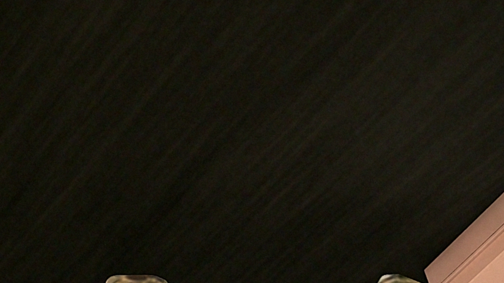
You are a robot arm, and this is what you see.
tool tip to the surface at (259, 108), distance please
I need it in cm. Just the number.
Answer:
5.0
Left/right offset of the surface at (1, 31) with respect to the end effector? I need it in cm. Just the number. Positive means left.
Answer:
+6.2
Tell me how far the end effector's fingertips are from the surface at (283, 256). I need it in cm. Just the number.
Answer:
5.6
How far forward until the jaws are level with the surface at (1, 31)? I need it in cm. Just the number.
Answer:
4.6
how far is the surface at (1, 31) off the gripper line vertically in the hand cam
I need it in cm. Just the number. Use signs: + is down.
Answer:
-4.1
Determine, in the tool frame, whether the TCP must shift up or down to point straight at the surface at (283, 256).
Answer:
down
